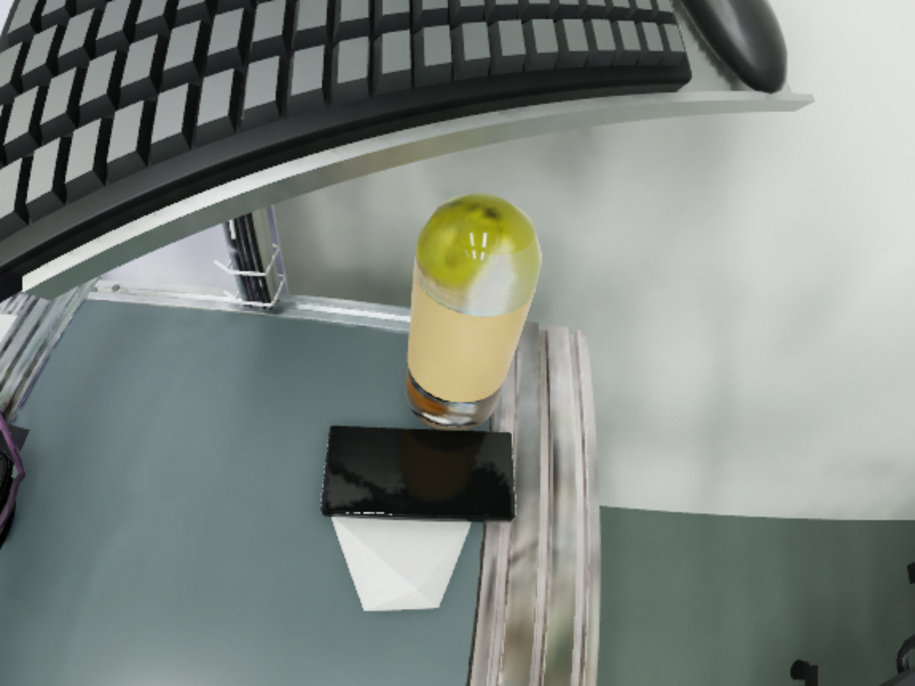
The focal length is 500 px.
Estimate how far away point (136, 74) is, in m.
0.09
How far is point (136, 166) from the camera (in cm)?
9.4
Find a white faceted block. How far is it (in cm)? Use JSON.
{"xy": [386, 573], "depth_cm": 30.6}
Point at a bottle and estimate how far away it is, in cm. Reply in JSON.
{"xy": [483, 299], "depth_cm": 25.7}
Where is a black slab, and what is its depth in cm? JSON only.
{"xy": [370, 471], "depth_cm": 34.8}
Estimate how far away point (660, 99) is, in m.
0.13
